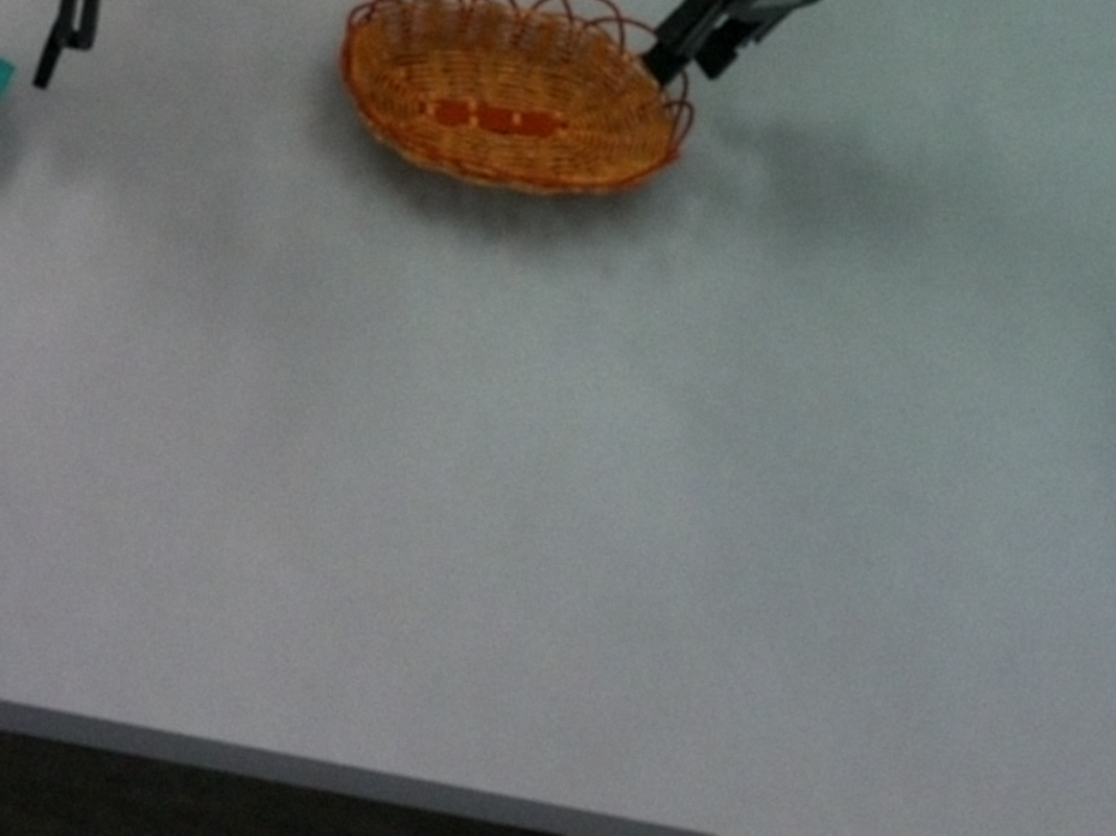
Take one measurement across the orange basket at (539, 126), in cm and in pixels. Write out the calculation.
Actual size ≈ 17.8 cm
Edge pixels: (340, 52), (693, 109)
Apparent size = √((693 − 340)² + (109 − 52)²) = 358 px
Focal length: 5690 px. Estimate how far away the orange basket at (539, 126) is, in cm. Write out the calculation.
Depth = focal length × actual size ÷ apparent size = 5690 × 17.8 ÷ 358 = 282.9 cm
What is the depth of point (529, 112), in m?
2.813
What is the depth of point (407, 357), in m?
2.709
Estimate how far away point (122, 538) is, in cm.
259.1
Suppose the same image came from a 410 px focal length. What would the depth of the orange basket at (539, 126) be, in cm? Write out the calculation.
Depth = focal length × actual size ÷ apparent size = 410 × 17.8 ÷ 358 = 20.4 cm
